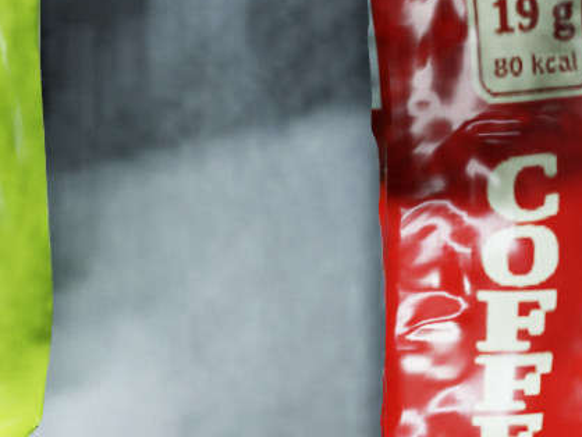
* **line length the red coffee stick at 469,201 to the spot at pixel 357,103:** 0.8 inches.
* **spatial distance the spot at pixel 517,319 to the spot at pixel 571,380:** 0.5 inches.
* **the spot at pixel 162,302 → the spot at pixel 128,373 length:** 0.4 inches.
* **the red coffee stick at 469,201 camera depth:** 4.5 inches.
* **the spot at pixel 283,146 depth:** 4.9 inches.
